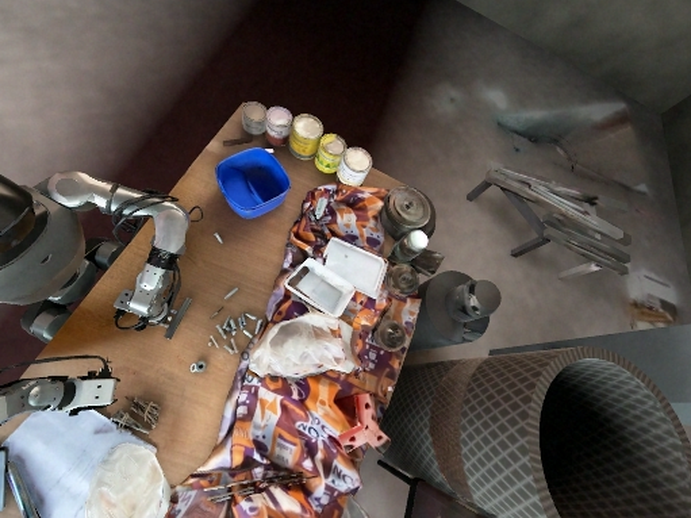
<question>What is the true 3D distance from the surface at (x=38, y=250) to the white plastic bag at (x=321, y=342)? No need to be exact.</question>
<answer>66 cm.</answer>
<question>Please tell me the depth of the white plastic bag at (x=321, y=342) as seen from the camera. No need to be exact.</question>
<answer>94 cm.</answer>
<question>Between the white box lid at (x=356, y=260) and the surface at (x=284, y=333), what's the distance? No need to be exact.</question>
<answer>35 cm.</answer>
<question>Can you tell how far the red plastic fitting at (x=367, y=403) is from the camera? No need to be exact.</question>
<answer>90 cm.</answer>
